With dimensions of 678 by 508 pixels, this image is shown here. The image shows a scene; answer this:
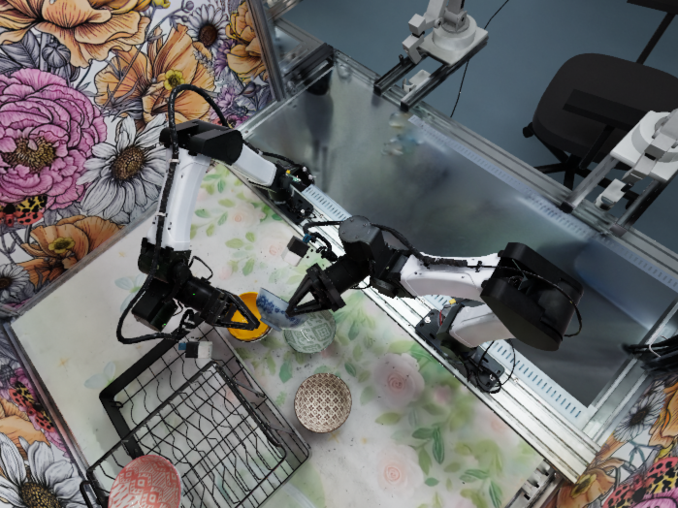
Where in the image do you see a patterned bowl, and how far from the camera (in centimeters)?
(139,487), 64.4 centimeters

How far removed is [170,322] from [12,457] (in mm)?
388

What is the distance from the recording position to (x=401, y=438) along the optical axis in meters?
0.836

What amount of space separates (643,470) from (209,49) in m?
1.247

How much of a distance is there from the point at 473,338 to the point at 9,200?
1059mm

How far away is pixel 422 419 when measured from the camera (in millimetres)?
849

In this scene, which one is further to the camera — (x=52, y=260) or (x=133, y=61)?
(x=52, y=260)

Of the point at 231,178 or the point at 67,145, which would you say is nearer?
the point at 67,145

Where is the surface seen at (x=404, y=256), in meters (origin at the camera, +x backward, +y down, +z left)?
(-0.723, 0.005, -0.116)

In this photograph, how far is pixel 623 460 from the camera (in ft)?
2.288

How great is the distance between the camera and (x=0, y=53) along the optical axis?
0.752 m

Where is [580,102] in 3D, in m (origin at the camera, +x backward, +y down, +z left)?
(-1.294, -0.469, -0.747)

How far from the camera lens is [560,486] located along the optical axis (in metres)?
0.819

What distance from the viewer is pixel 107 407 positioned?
854 millimetres

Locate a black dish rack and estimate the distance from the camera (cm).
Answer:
(148, 361), 91.4 cm

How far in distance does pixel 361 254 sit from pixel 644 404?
24.45 inches

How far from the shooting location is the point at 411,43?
1129 millimetres

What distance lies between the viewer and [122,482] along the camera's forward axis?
2.052ft

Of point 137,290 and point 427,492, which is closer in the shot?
point 427,492
